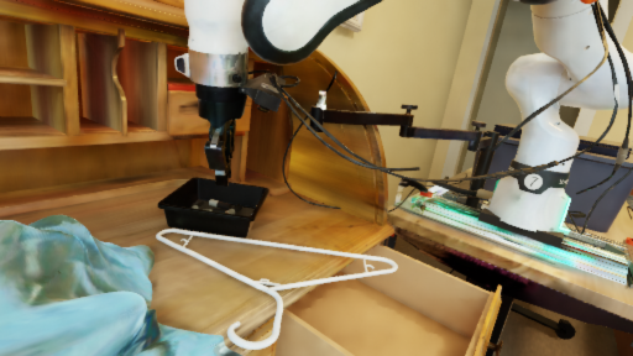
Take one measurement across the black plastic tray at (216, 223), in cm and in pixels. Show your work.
Actual span: about 17.8 cm
Edge pixels: (162, 199), (258, 213)
Span in the image = sqrt((258 - 162)^2 + (213 - 199)^2) = 97 px
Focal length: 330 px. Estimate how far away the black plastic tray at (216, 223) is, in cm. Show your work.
Depth = focal length * actual span / span in the image = 330 * 17.8 / 97 = 60.6 cm
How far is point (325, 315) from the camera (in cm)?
67.4
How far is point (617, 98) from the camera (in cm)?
49.6
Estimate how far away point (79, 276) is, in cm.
38.4
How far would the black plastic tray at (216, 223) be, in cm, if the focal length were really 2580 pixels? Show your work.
Depth = focal length * actual span / span in the image = 2580 * 17.8 / 97 = 473.4 cm
